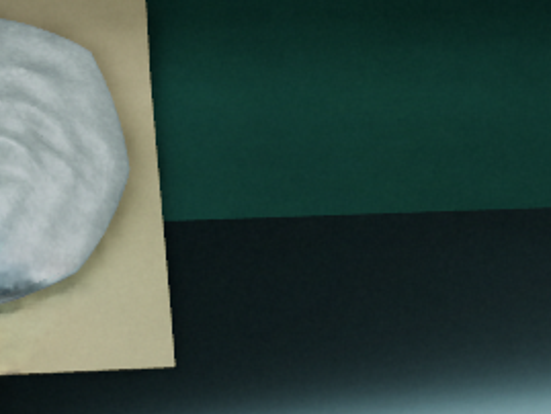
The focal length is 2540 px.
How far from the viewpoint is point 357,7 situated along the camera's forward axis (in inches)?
103.76

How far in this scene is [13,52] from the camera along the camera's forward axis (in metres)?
2.50

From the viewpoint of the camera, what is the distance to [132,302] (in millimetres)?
2455

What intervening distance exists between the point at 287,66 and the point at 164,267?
26.5 centimetres

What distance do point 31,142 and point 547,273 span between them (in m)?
0.53

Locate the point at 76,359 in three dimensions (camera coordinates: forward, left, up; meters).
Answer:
(2.426, 0.190, -0.146)

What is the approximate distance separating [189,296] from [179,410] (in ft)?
0.39

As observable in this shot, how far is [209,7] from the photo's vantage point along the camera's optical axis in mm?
2612

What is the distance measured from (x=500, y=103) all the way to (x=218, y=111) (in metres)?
0.29

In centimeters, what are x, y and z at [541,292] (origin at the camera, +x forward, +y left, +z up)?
(252.7, -26.6, -8.5)

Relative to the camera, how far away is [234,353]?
8.055 ft

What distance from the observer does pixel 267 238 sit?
2510 millimetres

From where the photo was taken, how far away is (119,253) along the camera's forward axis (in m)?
2.48

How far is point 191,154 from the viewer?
99.98 inches

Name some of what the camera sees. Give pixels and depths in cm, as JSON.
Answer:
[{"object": "gray plastic bag", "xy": [13, 144], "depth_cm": 241.8}]
